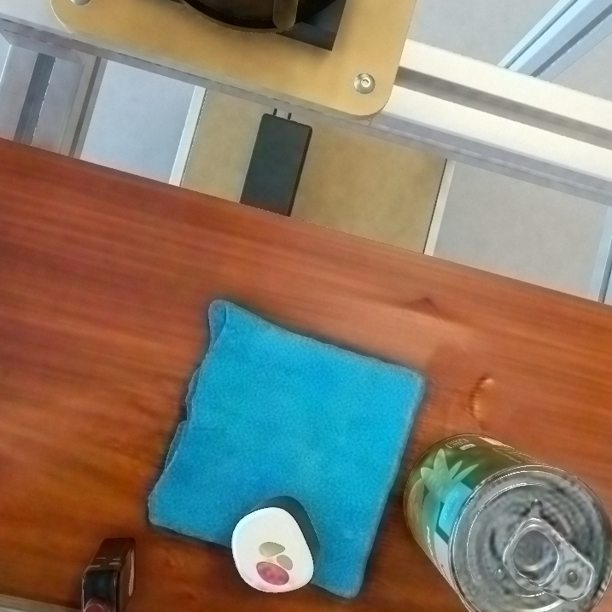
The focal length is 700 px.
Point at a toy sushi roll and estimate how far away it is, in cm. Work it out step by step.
Position in the image: (270, 536)
Edge pixels: (257, 505), (293, 590)
Size in the image = √((293 - 257)² + (590 - 505)²) = 92 px
True size ≈ 3.9 cm
Depth = focal length · true size / size in the image = 700 · 3.9 / 92 = 29.7 cm
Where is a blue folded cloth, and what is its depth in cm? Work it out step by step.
Position in the image: (241, 434)
Edge pixels: (186, 416), (393, 484)
Size in the image = √((393 - 186)² + (484 - 416)²) = 218 px
True size ≈ 10.3 cm
Depth = focal length · true size / size in the image = 700 · 10.3 / 218 = 33.1 cm
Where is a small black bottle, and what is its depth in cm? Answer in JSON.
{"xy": [117, 573], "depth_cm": 28.8}
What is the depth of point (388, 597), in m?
0.342
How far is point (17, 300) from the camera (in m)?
0.326
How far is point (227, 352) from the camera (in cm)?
32.7
